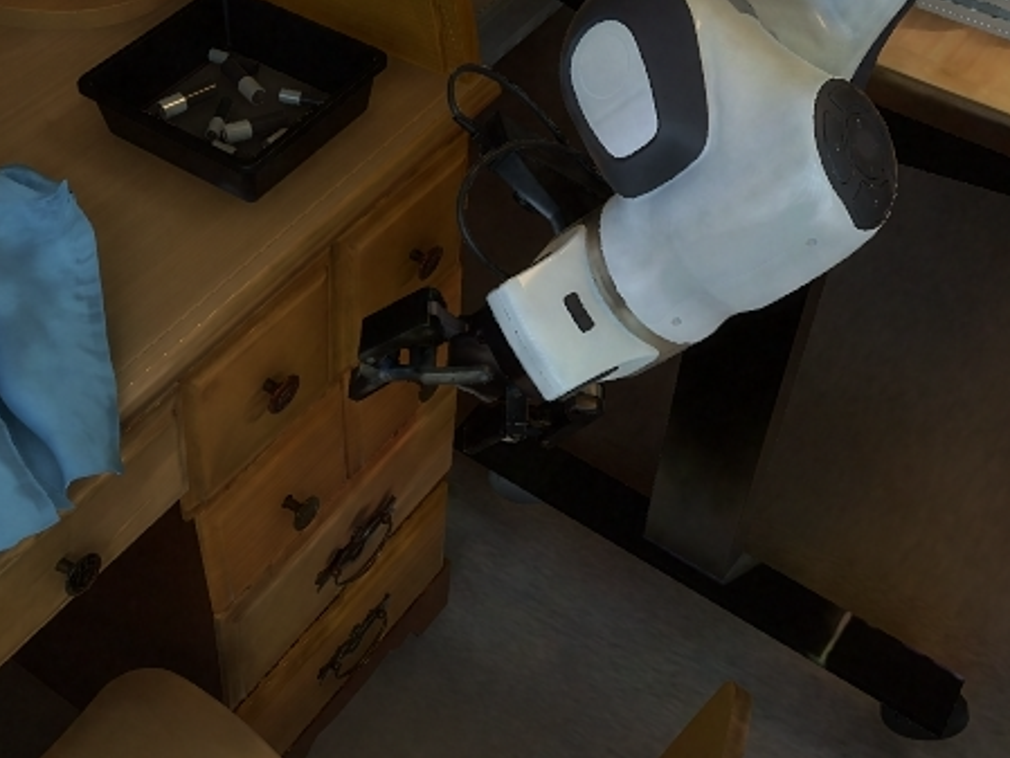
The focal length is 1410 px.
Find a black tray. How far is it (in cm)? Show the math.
Pixel: (250, 25)
Edges: (138, 38), (335, 136)
Apparent span = sqrt((335 - 138)^2 + (136 - 38)^2) = 220 px
Real span: about 17.3 cm
Depth = focal length * real span / apparent span = 1410 * 17.3 / 220 = 110.9 cm
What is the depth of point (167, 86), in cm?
111.5
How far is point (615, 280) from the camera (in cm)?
70.6
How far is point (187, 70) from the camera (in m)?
1.129
